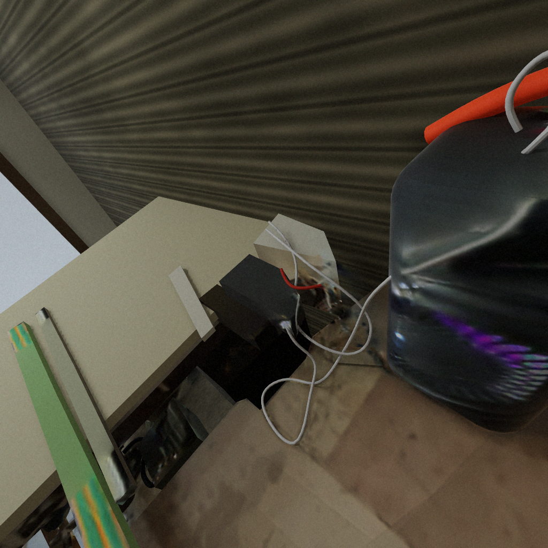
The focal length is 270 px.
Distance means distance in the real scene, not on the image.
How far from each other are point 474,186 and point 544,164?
0.135ft

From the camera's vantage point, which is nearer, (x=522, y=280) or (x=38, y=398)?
(x=522, y=280)

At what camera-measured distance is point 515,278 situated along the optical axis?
218mm

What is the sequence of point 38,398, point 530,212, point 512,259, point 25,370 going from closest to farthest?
point 530,212 → point 512,259 → point 38,398 → point 25,370

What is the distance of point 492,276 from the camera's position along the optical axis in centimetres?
23.1

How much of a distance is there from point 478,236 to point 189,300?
1.814 ft

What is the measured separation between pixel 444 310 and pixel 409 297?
1.48 inches

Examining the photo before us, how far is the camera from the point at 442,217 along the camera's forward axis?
230mm

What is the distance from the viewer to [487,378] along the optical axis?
0.314 m

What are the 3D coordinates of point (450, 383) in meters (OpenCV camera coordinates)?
(0.242, 0.149, 0.369)

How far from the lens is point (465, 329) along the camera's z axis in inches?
11.40

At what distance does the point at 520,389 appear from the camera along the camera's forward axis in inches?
11.47

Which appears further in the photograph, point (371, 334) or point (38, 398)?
point (38, 398)

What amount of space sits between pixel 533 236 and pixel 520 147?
0.075m

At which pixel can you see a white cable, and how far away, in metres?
(266,416), 0.489 metres

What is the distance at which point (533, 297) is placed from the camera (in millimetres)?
218

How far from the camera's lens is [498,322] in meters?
0.255

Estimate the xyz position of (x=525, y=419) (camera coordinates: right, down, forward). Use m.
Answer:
(0.314, 0.182, 0.337)
